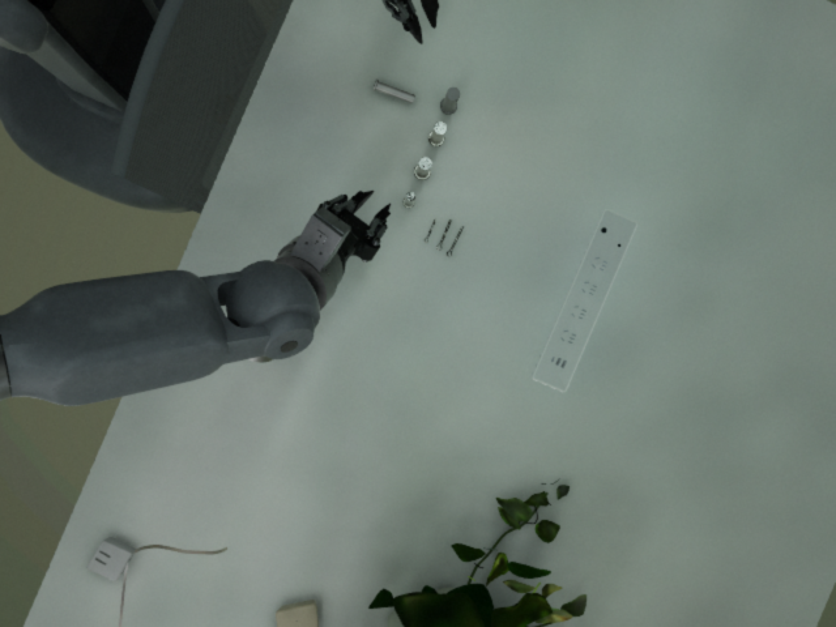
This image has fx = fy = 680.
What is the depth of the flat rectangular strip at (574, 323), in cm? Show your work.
Actual size ≈ 29.1 cm
Edge pixels: (548, 385), (621, 214)
Apparent size = sqrt((621 - 548)^2 + (385 - 214)^2) = 186 px
Depth = focal length * actual size / apparent size = 680 * 29.1 / 186 = 106.4 cm
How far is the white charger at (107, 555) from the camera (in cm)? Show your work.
Actual size ≈ 4.9 cm
Edge pixels: (96, 549), (125, 566)
Apparent size = sqrt((125 - 96)^2 + (566 - 549)^2) = 34 px
Depth = focal length * actual size / apparent size = 680 * 4.9 / 34 = 98.0 cm
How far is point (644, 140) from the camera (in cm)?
107.2
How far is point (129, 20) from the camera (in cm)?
118.6
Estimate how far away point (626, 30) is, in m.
1.066
